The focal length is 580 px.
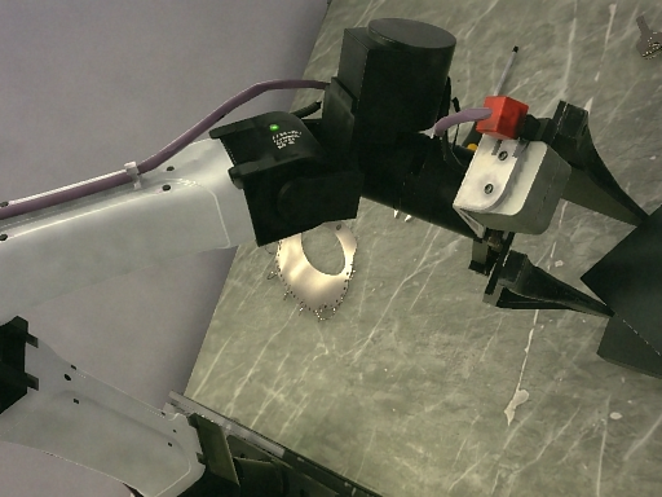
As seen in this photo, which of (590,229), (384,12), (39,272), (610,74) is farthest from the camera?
(384,12)

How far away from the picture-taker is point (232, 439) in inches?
27.82

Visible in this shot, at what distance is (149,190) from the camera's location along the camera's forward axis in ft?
1.14

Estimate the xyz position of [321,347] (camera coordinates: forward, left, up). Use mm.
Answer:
(702, 12, -119)

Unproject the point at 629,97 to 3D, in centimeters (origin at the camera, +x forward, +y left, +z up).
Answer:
(55.5, -28.3, 14.3)

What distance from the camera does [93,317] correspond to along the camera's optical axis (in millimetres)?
792

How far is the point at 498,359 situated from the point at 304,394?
0.25 m

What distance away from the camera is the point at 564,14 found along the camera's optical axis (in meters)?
0.65

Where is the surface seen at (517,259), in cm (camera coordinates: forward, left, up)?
(33.7, -10.8, -0.6)

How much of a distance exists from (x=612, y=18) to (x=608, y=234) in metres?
0.24

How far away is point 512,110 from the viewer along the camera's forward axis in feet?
0.96

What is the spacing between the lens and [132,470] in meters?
0.48

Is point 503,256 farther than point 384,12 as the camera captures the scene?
No

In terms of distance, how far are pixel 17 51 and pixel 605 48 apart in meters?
0.67

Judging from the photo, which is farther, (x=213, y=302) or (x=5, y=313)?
(x=213, y=302)

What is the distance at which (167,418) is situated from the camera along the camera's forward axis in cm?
51.8

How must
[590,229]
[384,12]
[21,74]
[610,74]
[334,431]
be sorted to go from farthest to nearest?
[384,12] → [21,74] → [334,431] → [610,74] → [590,229]

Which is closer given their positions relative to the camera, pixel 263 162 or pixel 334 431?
pixel 263 162

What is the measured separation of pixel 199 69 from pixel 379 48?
0.60 metres

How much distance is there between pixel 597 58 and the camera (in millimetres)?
594

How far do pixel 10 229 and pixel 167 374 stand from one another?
585 millimetres

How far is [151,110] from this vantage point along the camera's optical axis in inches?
32.56

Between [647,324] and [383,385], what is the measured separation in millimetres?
300
